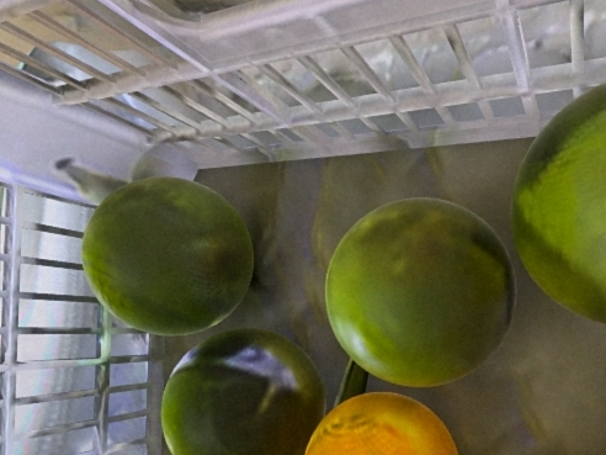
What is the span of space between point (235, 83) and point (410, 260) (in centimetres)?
7.9

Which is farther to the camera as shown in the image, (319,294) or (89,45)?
(319,294)

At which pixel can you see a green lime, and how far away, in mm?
(457, 281), 115 mm

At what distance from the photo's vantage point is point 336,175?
0.20 metres

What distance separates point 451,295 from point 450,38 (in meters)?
0.06

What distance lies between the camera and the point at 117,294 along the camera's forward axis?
6.87 inches

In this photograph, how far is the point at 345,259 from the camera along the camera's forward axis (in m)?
0.13

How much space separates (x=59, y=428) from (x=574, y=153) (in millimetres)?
212

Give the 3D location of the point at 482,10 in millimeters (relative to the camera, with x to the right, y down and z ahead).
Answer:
(39, -45, 105)

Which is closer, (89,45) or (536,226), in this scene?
(536,226)

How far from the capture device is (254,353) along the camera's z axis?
0.16 m

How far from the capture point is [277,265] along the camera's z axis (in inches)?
8.28

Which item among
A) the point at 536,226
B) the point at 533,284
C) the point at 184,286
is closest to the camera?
the point at 536,226

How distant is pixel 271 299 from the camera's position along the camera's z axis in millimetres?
209

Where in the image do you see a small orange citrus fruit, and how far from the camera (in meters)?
(394,449), 0.124 meters

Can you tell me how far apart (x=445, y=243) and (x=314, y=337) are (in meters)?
0.09

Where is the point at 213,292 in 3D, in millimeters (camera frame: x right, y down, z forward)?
(-31, 26, 179)

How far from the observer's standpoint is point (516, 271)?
15.3cm

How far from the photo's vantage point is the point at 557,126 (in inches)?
4.25
